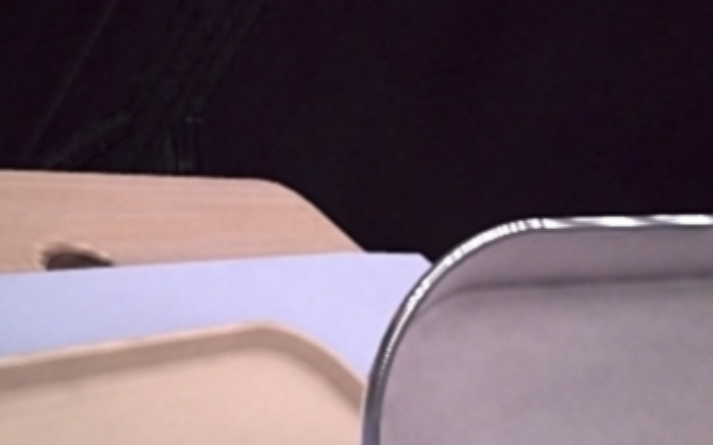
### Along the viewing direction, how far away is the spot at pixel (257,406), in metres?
From the viewpoint of this photo, the spot at pixel (257,406) is 0.501 m away.

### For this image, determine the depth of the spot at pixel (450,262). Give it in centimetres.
Along the camera's viewing axis, the spot at pixel (450,262) is 17.8 cm out.

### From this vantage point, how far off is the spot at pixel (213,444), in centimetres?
Looking through the camera, the spot at pixel (213,444) is about 46.2 cm away.

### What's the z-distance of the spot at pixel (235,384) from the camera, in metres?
The spot at pixel (235,384) has a depth from the camera of 0.506 m.

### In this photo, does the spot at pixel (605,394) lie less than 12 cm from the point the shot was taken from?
no

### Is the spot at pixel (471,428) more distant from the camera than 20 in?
no

